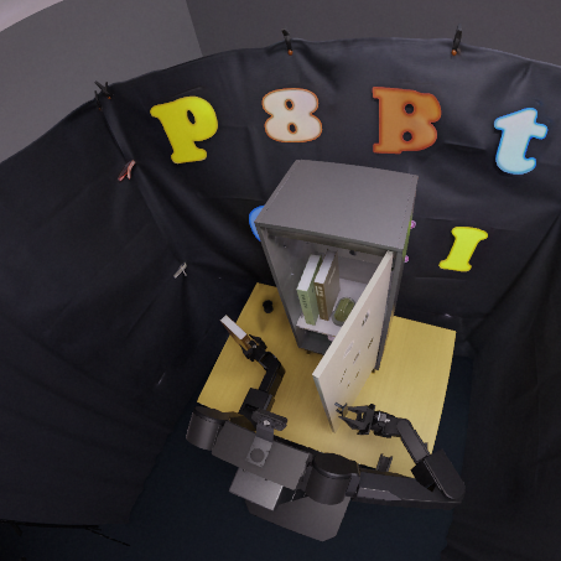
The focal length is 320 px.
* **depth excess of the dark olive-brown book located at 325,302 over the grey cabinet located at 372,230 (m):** 0.455
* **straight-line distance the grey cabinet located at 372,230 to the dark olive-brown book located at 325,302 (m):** 0.504
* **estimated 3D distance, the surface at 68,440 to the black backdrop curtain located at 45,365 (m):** 0.486
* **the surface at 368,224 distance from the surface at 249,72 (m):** 0.660
